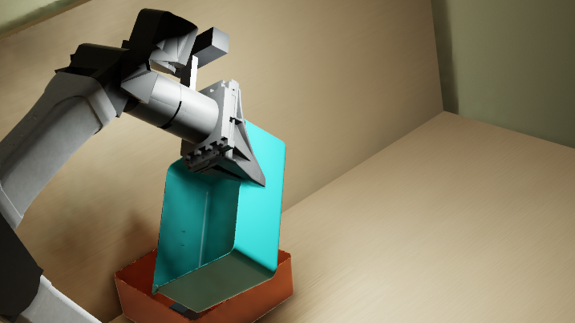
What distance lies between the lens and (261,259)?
1.381 meters

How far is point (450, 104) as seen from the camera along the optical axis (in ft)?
7.223

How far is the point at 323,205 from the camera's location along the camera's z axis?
1.889 metres

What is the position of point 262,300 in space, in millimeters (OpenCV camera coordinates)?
(-35, 195, 1636)

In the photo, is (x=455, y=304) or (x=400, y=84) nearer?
(x=455, y=304)

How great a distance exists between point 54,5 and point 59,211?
0.915ft

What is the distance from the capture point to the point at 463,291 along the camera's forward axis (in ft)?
5.330

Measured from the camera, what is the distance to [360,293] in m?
1.660

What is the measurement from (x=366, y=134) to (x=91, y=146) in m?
0.551

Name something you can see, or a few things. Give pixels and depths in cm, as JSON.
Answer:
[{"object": "teal bin", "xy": [209, 247], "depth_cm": 154.9}]

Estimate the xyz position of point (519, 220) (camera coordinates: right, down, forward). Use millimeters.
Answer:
(347, 89, 1755)

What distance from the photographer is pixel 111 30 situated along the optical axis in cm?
157.8

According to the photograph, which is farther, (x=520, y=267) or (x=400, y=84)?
(x=400, y=84)

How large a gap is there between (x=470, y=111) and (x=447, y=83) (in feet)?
0.326

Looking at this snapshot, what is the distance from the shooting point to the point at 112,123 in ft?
5.311

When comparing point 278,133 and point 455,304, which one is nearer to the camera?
point 455,304

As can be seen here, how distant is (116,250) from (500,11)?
3.114 ft

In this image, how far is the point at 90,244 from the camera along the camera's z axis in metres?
1.646
